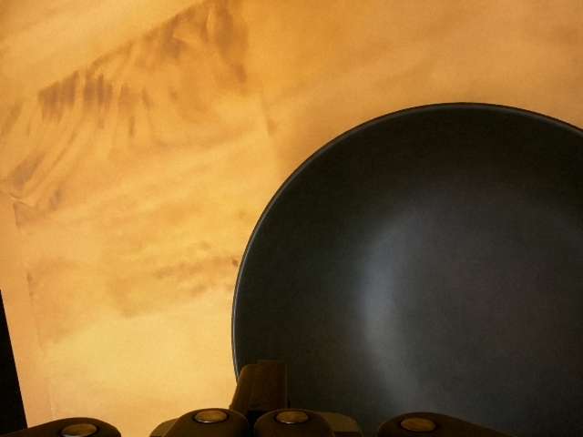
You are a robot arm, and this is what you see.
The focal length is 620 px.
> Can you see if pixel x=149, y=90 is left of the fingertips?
Yes
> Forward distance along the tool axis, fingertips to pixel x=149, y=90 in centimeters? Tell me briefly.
Approx. 21.2 centimetres.
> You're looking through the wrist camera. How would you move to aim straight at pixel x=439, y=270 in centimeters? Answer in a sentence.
Slide 7.0 centimetres right and 1.8 centimetres up.
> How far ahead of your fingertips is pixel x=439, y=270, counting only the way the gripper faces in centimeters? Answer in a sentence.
Pixel x=439, y=270 is 12.8 centimetres ahead.
